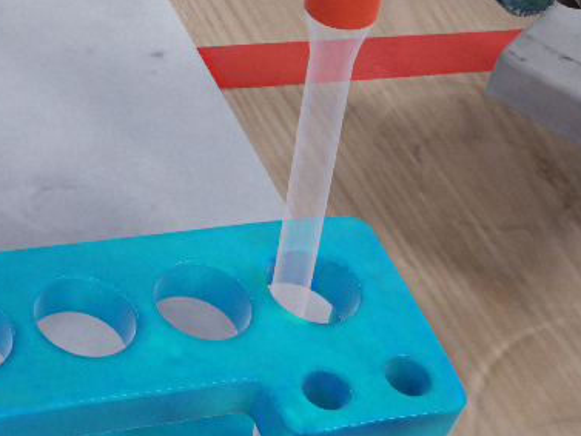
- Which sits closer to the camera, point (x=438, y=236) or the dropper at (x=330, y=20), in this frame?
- The dropper at (x=330, y=20)
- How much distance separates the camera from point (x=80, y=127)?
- 42.9 cm
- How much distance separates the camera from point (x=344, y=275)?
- 29.9 cm
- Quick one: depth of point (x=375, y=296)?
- 29.4 cm
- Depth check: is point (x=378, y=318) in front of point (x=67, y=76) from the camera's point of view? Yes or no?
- Yes
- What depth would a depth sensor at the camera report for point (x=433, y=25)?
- 50.9 cm
